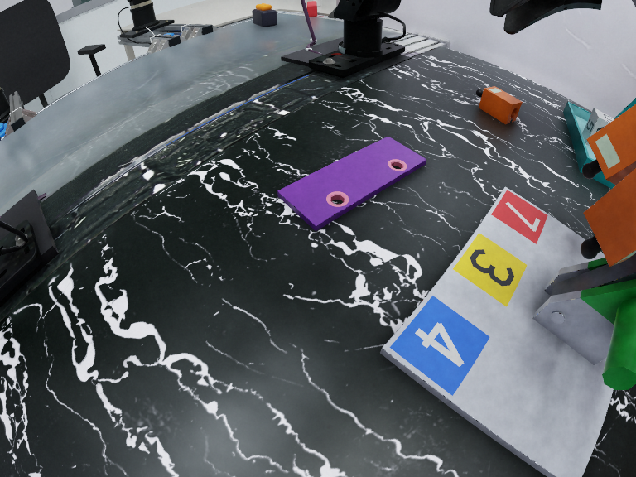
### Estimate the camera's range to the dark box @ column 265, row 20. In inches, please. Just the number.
25.2

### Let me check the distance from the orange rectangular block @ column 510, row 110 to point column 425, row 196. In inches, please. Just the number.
8.2

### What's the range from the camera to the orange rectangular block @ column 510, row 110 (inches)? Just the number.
12.8

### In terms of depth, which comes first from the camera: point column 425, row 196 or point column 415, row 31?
point column 425, row 196

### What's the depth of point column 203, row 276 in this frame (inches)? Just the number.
8.0

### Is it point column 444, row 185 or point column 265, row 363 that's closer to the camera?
point column 265, row 363

